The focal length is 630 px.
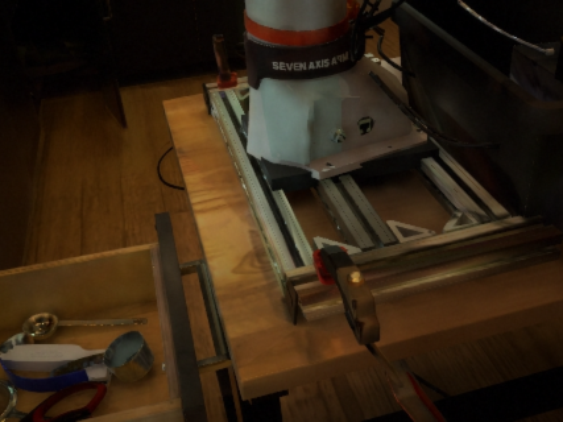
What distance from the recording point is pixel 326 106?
2.245 ft

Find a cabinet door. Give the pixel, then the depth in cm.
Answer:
[3,152], 175.5 cm

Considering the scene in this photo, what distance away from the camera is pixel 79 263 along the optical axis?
77.3cm

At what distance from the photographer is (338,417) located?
4.553 feet

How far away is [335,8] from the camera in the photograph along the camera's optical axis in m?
0.647

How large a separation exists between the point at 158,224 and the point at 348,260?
12.78 inches

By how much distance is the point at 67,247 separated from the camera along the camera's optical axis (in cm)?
194.8

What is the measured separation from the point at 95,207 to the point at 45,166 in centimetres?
39.4

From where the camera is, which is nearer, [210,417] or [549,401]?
[549,401]

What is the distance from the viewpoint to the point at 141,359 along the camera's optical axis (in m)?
0.704

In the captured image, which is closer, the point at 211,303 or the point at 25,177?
the point at 211,303

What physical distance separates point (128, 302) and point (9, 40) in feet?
5.422

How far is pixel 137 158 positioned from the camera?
238.3 cm

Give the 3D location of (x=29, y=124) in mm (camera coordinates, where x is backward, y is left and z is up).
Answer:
(-2209, 890, 305)

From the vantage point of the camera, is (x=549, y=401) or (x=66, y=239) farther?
(x=66, y=239)

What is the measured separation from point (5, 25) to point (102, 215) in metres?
0.725

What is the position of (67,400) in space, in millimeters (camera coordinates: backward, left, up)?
(-706, 241, -213)

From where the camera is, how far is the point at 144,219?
80.72 inches
